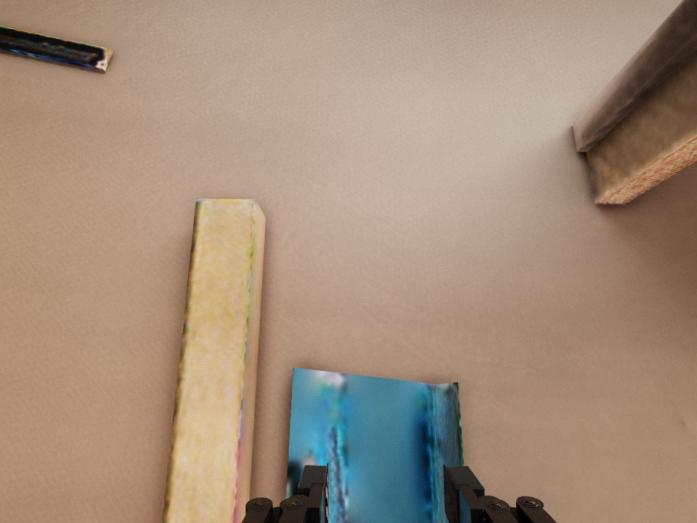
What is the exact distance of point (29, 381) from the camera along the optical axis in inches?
8.63

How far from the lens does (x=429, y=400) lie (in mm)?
211

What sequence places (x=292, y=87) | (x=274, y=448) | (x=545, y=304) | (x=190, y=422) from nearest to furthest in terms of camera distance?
1. (x=190, y=422)
2. (x=274, y=448)
3. (x=545, y=304)
4. (x=292, y=87)

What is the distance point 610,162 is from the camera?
0.233 metres

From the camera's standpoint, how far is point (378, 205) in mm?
248

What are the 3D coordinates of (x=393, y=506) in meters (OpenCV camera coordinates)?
(0.023, 0.125, 0.201)

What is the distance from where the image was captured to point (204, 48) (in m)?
0.280

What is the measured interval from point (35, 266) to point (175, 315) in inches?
3.65

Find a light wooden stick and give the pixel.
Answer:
(230, 390)

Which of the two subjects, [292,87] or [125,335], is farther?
[292,87]

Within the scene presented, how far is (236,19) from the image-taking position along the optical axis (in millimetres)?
287

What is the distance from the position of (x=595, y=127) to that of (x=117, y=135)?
302mm

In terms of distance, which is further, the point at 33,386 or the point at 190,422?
the point at 33,386

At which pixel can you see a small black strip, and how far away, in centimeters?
[77, 53], 27.5 centimeters

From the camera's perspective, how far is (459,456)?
16.1cm

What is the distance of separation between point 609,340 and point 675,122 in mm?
117

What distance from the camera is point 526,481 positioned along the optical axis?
20.5 cm

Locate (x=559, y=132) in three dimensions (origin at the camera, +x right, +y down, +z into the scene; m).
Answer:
(0.140, -0.086, 0.262)

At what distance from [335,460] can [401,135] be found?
199mm
